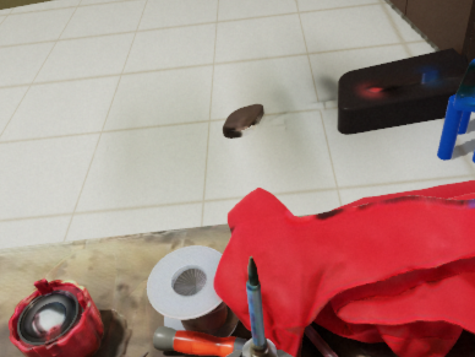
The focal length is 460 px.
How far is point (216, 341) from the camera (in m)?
0.286
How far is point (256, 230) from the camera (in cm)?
29.2
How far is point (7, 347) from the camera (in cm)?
31.4
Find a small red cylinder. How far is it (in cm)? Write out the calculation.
Position in the image: (60, 315)
Opposite edges: (26, 296), (92, 355)
Apparent size = √((92 - 26)² + (355 - 296)²) = 89 px
True size ≈ 5.7 cm
Distance from the camera = focal length × true size / apparent size = 460 × 5.7 / 89 = 29.5 cm
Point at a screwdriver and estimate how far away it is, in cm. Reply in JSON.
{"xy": [162, 334], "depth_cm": 29.1}
